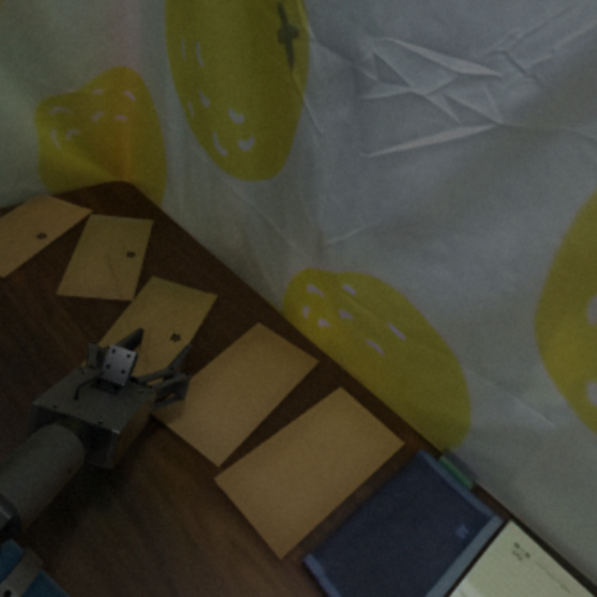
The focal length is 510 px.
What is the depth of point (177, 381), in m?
0.551
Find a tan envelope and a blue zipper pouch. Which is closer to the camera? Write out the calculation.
Tan envelope: at (110, 259), depth ≈ 79.3 cm
Blue zipper pouch: at (375, 586), depth ≈ 48.5 cm
Depths: 48.5 < 79.3
Closer to the camera: blue zipper pouch
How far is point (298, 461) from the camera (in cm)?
57.9
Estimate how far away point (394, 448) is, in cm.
61.2
